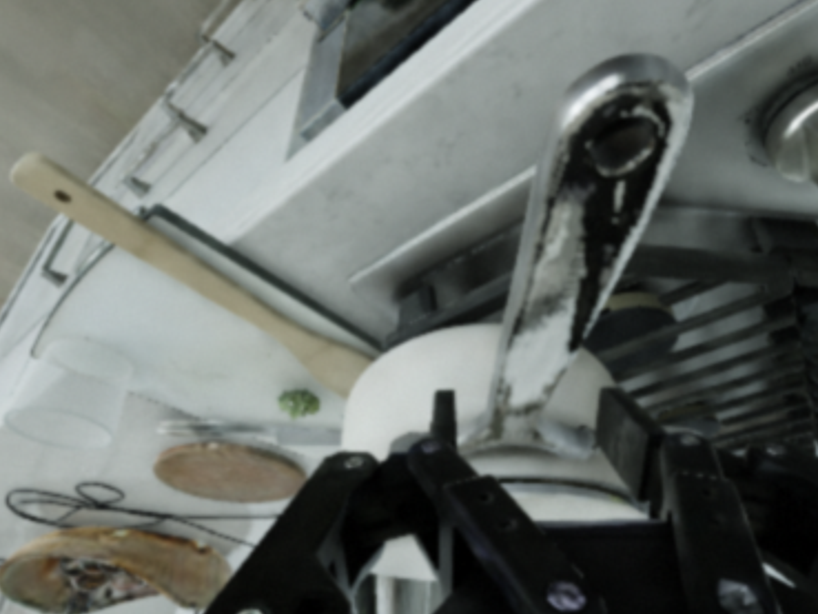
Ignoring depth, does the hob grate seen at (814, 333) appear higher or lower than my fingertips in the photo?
The hob grate seen at (814, 333) is higher in the photo.
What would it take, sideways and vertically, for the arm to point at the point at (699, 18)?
About 8.6 cm to the right and 13.9 cm up.
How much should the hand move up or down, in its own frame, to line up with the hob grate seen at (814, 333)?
The gripper's vertical error to the hob grate seen at (814, 333), expressed in its own frame, is 2.6 cm down.
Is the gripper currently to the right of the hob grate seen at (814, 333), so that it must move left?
nope
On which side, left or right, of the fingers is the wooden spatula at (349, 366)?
Pretty sure it's left.
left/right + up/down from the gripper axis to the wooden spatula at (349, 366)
Aligning the claw with the wooden spatula at (349, 366) in gripper coordinates takes 10.0 cm to the left and 7.1 cm down.
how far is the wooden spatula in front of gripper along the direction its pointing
22.6 cm forward.
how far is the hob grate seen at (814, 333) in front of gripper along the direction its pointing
Approx. 16.6 cm.
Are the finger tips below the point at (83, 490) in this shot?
Nope.
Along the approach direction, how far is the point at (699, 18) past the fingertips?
10.2 cm forward.
